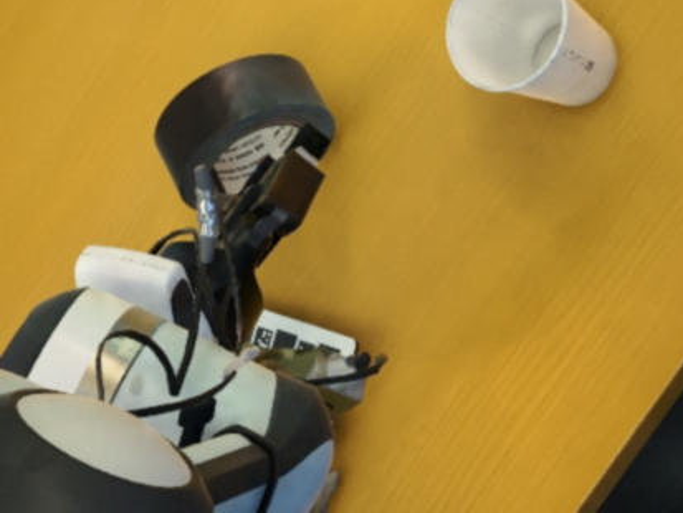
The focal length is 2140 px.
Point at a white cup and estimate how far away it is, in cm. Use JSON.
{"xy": [534, 45], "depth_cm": 149.4}
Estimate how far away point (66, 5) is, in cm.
172.8
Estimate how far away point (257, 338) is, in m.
1.55
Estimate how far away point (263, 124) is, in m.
1.50
